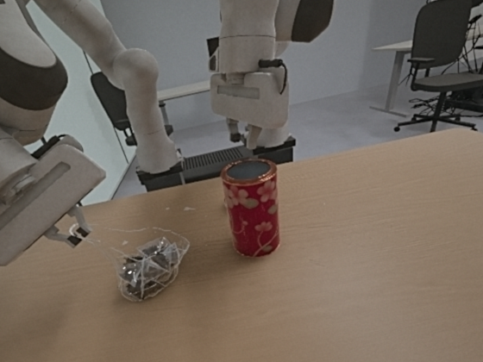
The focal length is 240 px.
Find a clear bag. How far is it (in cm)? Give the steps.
Pixel: (106, 244)
Endpoints: (126, 298), (129, 231)
Apparent span = √((129 - 126)² + (298 - 231)²) = 67 px
Real span ≈ 12.0 cm
Distance = focal length × real span / apparent span = 240 × 12.0 / 67 = 43.0 cm
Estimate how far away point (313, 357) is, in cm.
32.6
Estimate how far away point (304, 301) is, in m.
0.395
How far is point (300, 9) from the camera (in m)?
0.382
